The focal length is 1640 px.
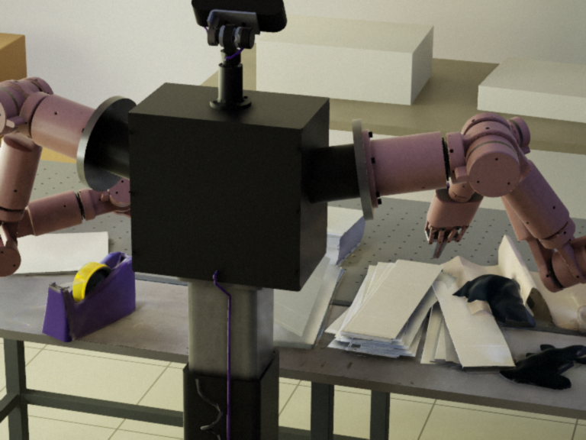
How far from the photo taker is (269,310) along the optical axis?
9.296 feet

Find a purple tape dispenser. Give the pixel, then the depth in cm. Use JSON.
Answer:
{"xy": [65, 318], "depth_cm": 308.4}

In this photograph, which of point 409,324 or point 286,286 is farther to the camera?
point 409,324

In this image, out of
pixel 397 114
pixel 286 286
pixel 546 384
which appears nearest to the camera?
pixel 286 286

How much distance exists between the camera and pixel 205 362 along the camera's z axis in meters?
2.804

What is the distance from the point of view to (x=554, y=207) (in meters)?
2.756

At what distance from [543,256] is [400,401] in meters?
1.873

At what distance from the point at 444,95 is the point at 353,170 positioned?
6.847 ft

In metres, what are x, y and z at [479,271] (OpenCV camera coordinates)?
(0.387, 0.107, 3.407)

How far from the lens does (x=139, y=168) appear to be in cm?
267.6

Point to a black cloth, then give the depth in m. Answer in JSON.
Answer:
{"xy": [529, 370], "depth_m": 2.971}

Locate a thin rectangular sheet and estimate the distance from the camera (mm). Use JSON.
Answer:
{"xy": [471, 329], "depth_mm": 3117}

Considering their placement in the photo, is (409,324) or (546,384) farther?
(409,324)

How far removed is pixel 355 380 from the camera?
9.747ft

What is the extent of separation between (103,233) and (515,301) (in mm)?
940

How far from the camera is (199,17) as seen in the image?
2.686 metres

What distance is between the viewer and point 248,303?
2.742 metres

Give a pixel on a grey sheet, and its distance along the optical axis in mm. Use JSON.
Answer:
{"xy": [390, 302], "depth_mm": 3200}

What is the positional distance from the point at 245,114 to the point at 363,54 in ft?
6.474

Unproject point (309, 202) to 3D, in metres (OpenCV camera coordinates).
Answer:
(0.027, -0.029, 2.675)

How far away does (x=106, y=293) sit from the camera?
10.331 ft
